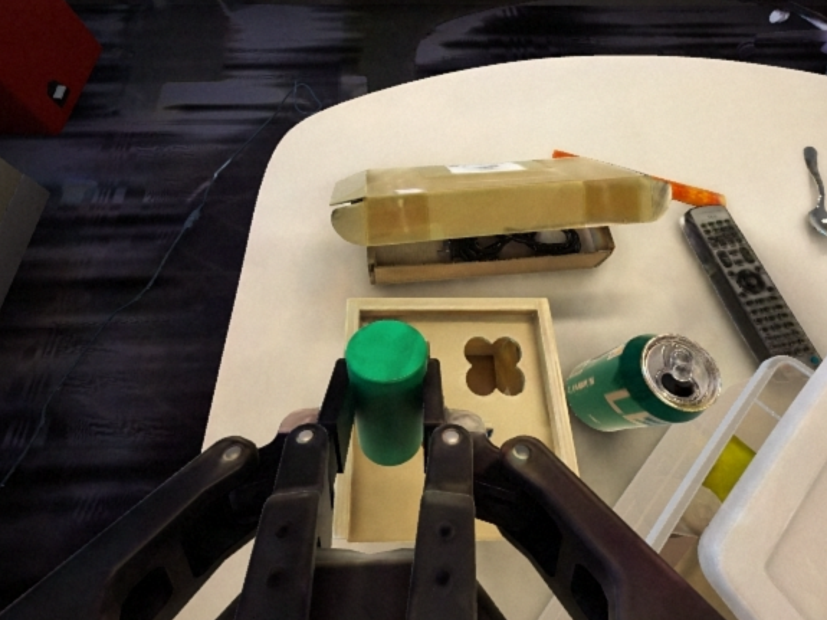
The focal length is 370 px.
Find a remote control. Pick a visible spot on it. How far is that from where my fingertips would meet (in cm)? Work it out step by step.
Where the fingertips would meet: at (388, 377), depth ≈ 15.1 cm
Remote control: at (711, 243), depth ≈ 41.7 cm
Ahead = object depth − fingertip depth = 41.7 − 15.1 = 26.6 cm
Right of the fingertips ≈ 34.7 cm
Down from the fingertips ≈ -8.2 cm
Total distance = √(ahead² + right² + down²) = √(26.6² + 34.7² + (-8.2)²) = 44.5 cm
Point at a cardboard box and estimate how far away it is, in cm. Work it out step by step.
Pixel: (583, 194)
Edge pixels: (335, 229), (668, 208)
Apparent size = √((668 − 335)² + (229 − 208)²) = 334 px
Real size ≈ 29.7 cm
Distance = focal length × real size ÷ apparent size = 370 × 29.7 ÷ 334 = 32.9 cm
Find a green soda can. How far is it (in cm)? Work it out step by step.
Pixel: (626, 384)
Edge pixels: (566, 389), (719, 372)
Apparent size = √((719 − 566)² + (389 − 372)²) = 154 px
Real size ≈ 11.8 cm
Distance = focal length × real size ÷ apparent size = 370 × 11.8 ÷ 154 = 28.4 cm
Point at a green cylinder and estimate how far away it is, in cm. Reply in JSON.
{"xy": [390, 380], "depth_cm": 12.2}
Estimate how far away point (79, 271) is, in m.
1.216
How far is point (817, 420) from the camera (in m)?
0.238
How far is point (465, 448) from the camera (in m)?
0.100
